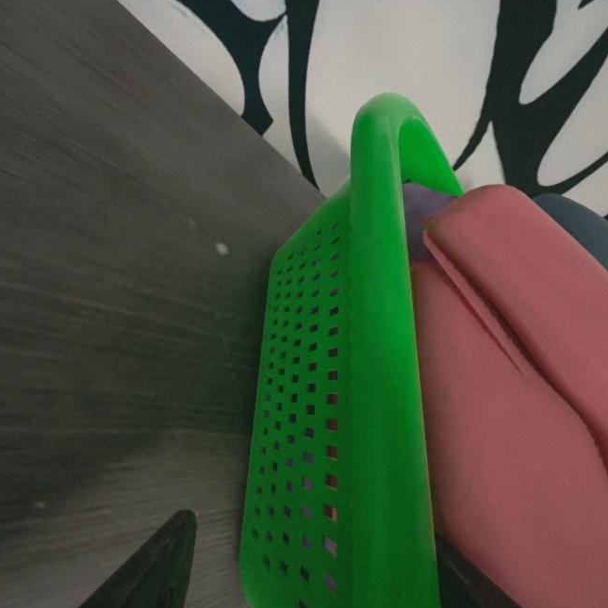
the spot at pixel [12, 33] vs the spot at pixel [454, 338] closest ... The spot at pixel [454, 338]
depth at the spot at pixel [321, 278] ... 11 cm
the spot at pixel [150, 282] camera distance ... 11 cm
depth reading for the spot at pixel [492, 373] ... 8 cm
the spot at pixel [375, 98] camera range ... 9 cm
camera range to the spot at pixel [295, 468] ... 9 cm
